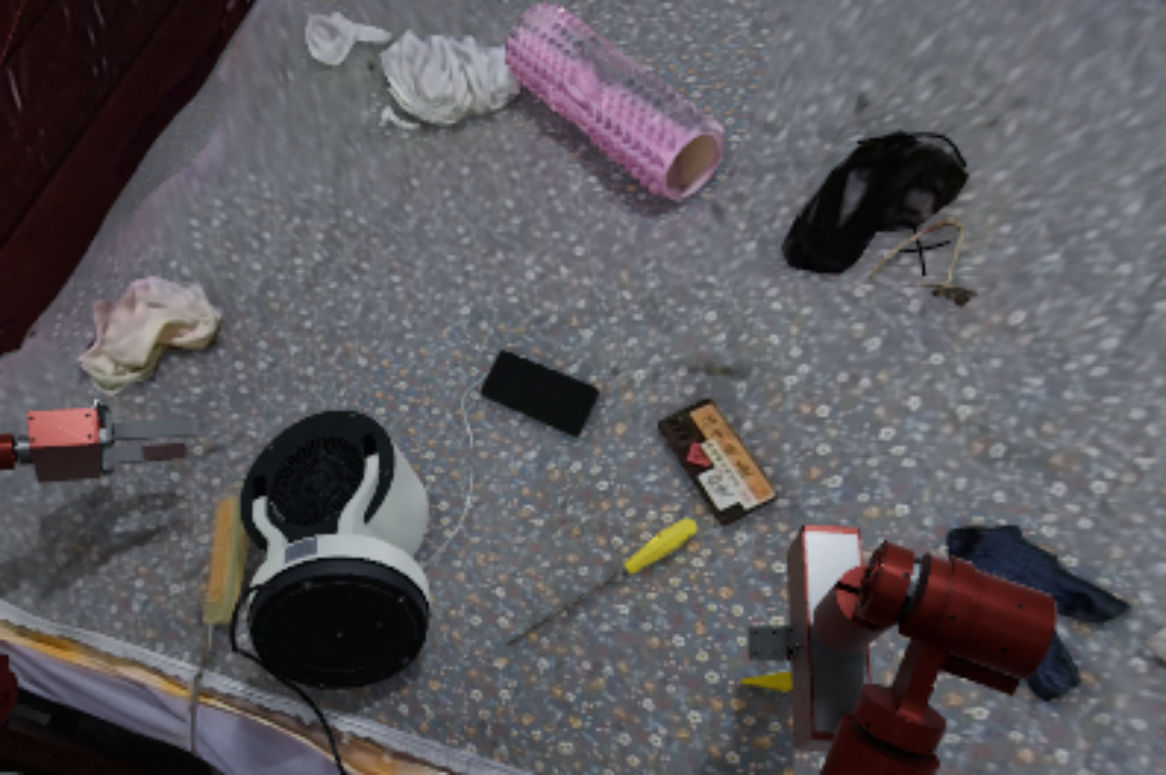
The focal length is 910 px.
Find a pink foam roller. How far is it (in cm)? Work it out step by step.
Location: (577, 86)
Edges: (585, 131), (639, 67)
Size in pixels = √((639 − 585)² + (131 − 67)²) = 84 px
Real size ≈ 11.2 cm
Depth = focal length × real size ÷ size in pixels = 910 × 11.2 ÷ 84 = 121.3 cm
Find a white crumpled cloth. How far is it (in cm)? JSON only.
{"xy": [456, 92], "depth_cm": 146.2}
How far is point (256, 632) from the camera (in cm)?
96.5
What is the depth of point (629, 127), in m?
1.23
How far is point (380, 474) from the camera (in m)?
1.05
